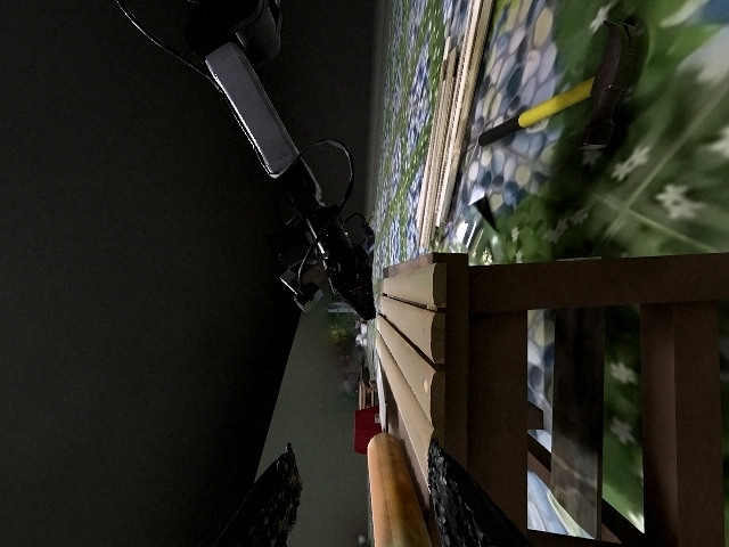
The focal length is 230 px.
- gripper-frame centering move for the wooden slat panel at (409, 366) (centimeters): right: 2.9 / down: 1.7
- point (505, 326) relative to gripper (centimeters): right: 9.7 / up: 0.5 / forward: 9.3
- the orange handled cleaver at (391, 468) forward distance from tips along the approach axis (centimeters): 8.4
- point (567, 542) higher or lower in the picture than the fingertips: lower
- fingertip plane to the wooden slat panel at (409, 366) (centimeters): 8.0
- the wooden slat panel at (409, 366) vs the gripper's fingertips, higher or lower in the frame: higher
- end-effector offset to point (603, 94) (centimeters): right: 28.4 / up: 23.0 / forward: 25.3
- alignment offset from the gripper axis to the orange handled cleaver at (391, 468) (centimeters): right: 2.0 / down: 10.4
